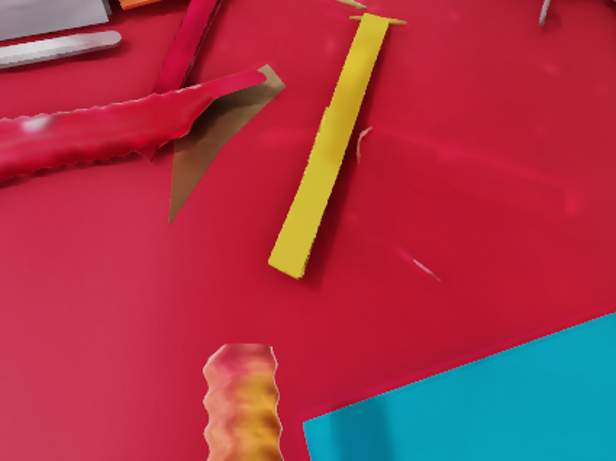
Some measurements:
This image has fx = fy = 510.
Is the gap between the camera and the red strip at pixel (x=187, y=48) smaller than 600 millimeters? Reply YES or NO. YES
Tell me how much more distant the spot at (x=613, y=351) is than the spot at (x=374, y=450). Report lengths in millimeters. 26
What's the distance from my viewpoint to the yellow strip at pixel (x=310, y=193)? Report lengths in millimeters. 197
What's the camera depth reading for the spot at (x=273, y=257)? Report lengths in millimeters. 180
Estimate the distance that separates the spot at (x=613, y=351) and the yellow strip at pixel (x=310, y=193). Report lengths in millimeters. 124
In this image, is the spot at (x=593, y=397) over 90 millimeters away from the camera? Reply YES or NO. YES
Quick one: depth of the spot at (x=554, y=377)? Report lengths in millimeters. 183
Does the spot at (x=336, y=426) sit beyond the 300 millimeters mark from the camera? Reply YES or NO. NO
